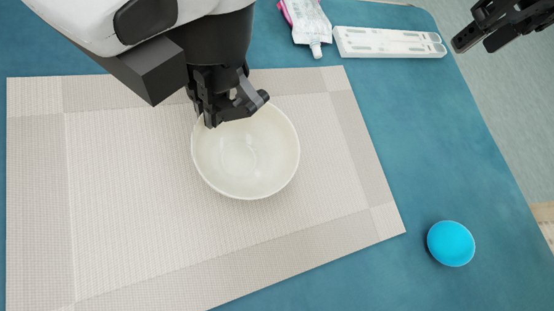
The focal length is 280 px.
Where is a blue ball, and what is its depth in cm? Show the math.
Pixel: (453, 241)
Opposite edges: (450, 220), (450, 265)
Apparent span = 265 - 220 = 45 px
Actual span: about 6.3 cm
Depth = focal length * actual span / apparent span = 280 * 6.3 / 45 = 39.2 cm
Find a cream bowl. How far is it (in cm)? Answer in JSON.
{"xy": [261, 146], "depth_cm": 36.6}
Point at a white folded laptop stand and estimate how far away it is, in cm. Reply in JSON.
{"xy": [383, 39], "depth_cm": 56.7}
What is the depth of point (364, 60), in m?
0.547
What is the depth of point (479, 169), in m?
0.553
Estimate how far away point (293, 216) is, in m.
0.377
